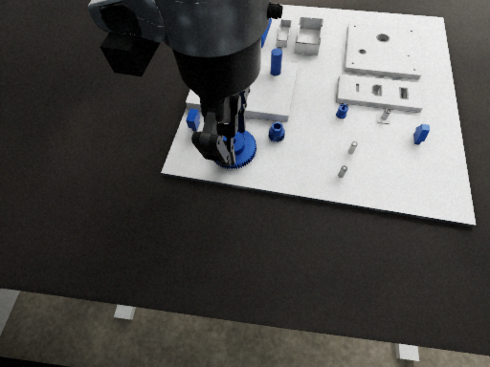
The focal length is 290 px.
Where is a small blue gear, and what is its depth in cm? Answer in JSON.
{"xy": [276, 127], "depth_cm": 39.3}
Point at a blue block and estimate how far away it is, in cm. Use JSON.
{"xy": [421, 134], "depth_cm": 37.0}
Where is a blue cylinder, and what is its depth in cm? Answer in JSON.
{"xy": [278, 56], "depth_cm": 40.8}
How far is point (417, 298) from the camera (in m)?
0.307
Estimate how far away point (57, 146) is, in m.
0.420
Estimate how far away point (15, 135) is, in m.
0.433
